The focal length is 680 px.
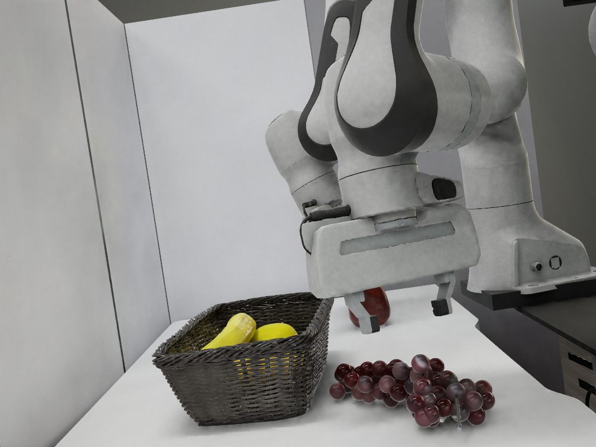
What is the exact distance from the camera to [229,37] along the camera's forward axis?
4.862 ft

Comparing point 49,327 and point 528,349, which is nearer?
point 49,327

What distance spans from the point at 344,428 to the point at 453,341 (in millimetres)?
340

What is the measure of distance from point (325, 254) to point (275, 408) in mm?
199

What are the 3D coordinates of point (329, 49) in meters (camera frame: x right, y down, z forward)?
(0.051, -0.276, 1.082)

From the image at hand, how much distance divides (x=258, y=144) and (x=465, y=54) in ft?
1.814

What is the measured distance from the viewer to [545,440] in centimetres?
62.4

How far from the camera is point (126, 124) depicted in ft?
4.525

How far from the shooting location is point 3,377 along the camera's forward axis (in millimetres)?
750

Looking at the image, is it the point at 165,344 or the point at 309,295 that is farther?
the point at 309,295

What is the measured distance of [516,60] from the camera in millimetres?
1038

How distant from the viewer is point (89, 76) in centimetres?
116.3

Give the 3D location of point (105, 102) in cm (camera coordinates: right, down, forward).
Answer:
(-35.0, -22.1, 124.4)

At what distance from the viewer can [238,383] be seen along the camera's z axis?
0.763m

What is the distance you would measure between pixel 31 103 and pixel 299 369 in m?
0.506

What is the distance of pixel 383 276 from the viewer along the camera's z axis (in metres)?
0.717

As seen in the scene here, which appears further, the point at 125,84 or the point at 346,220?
the point at 125,84
